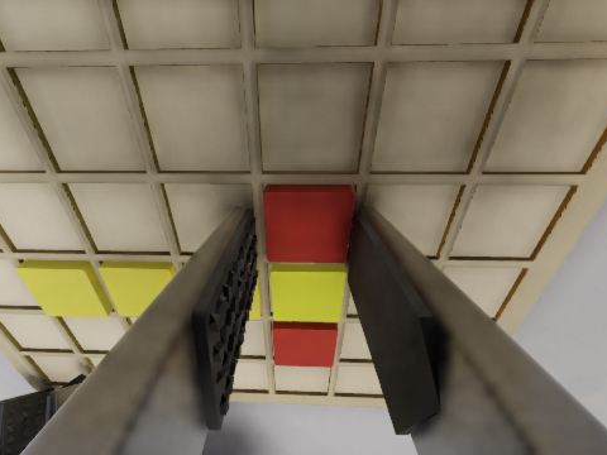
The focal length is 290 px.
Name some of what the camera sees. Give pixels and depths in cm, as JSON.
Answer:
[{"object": "red tile", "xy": [321, 220], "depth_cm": 8.4}, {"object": "yellow tile", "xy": [300, 292], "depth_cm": 10.0}]

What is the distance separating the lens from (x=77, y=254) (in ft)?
0.304

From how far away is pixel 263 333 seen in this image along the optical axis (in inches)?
4.62

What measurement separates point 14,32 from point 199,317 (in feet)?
0.260

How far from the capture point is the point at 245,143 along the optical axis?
0.076 m

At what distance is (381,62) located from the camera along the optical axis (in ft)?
0.215

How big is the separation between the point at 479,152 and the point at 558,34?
0.086 feet

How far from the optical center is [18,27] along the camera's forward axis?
5.9cm

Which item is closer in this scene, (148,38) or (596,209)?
(148,38)

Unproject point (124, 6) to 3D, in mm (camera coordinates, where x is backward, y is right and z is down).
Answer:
(-59, -39, -47)

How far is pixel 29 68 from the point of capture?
6.4 centimetres

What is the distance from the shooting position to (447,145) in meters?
0.078

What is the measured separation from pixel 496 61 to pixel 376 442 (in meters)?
0.221

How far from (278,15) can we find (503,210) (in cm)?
8.1

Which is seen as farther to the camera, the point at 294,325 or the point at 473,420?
the point at 294,325

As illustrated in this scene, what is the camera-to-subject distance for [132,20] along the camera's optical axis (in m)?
0.060

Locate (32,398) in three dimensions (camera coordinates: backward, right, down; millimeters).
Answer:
(-129, -132, 83)

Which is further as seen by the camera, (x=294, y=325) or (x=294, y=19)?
(x=294, y=325)
